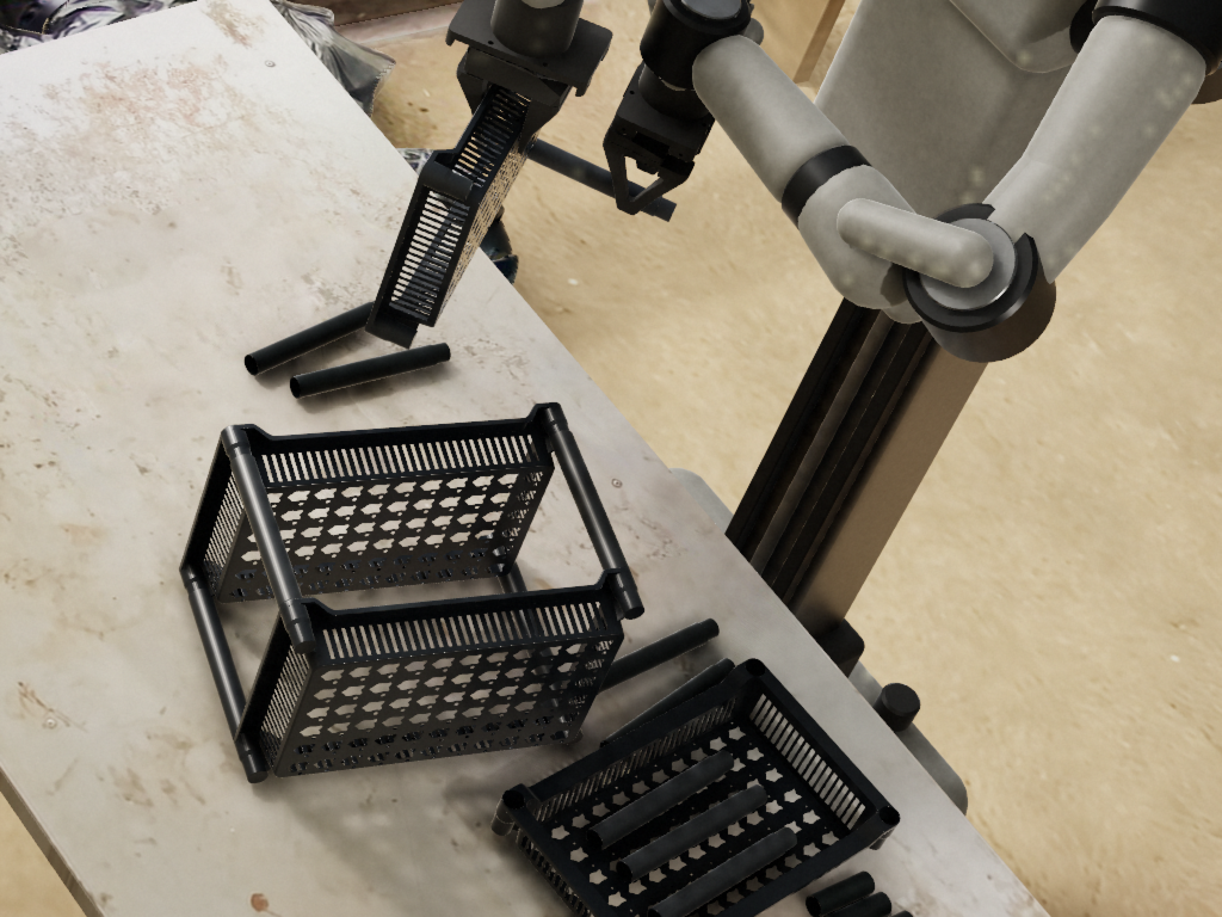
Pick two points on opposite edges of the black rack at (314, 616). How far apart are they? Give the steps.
True span ≈ 25.5 cm
Edges: (249, 694), (619, 648)
Apparent span = sqrt((619 - 249)^2 + (694 - 648)^2) = 373 px
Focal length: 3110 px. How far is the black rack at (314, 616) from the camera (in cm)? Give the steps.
Depth = focal length * true span / apparent span = 3110 * 25.5 / 373 = 212.6 cm
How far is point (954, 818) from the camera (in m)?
2.309
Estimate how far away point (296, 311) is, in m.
2.451
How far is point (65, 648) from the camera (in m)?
2.171
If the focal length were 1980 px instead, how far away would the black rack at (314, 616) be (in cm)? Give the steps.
Depth = focal length * true span / apparent span = 1980 * 25.5 / 373 = 135.4 cm
